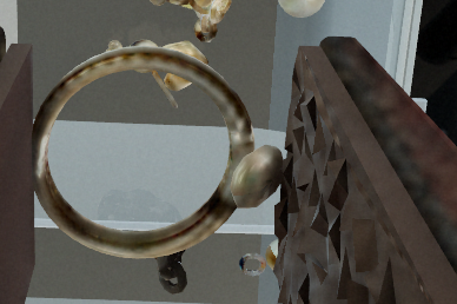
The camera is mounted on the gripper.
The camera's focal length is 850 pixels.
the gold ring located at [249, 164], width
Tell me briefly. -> Around 22 millimetres, I'd say.
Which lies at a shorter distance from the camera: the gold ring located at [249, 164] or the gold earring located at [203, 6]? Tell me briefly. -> The gold ring, I think.
